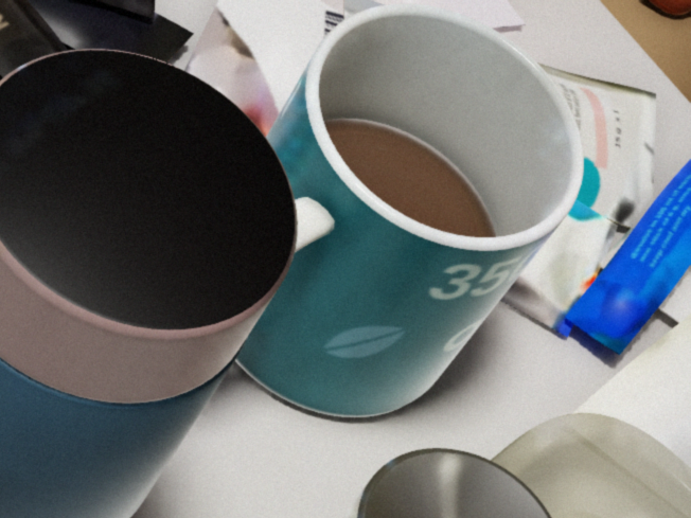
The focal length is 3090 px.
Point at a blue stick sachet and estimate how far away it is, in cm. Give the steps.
Position in the image: (642, 267)
Edges: (627, 238), (680, 279)
Span in pixels = √((680 - 627)² + (279 - 238)²) = 67 px
Real span ≈ 2.1 cm
Depth = focal length · real span / span in pixels = 3090 · 2.1 / 67 = 96.9 cm
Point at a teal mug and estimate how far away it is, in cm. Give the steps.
Position in the image: (412, 149)
Edges: (287, 401), (499, 31)
Span in pixels = √((499 - 287)² + (401 - 31)²) = 426 px
Real span ≈ 11.9 cm
Depth = focal length · real span / span in pixels = 3090 · 11.9 / 426 = 86.3 cm
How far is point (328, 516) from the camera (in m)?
0.859
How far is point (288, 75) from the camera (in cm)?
92.2
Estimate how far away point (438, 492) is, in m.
0.778
